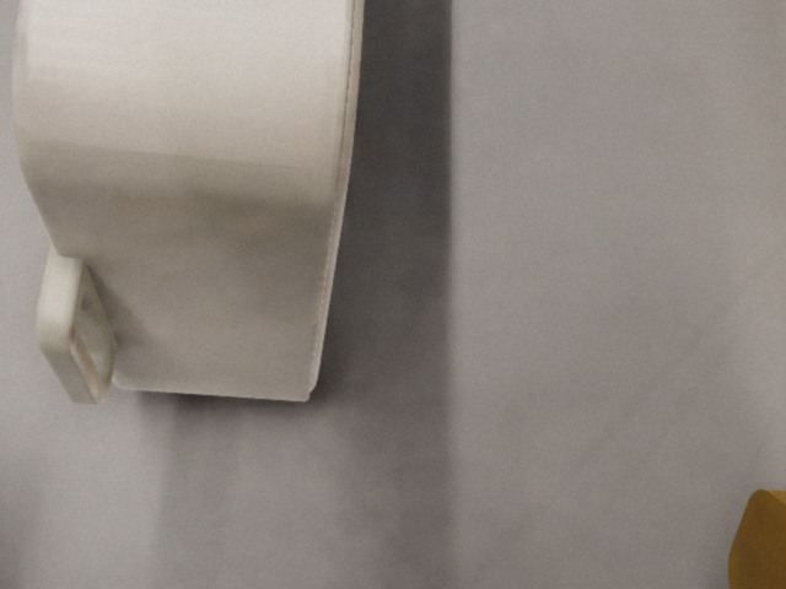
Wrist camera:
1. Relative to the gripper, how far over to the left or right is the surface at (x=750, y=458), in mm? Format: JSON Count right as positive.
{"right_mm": 65}
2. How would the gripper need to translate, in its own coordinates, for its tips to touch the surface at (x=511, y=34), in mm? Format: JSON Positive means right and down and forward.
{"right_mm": 33, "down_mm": -26, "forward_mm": 101}
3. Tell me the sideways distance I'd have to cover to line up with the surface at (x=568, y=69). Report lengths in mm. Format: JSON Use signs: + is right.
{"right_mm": 43}
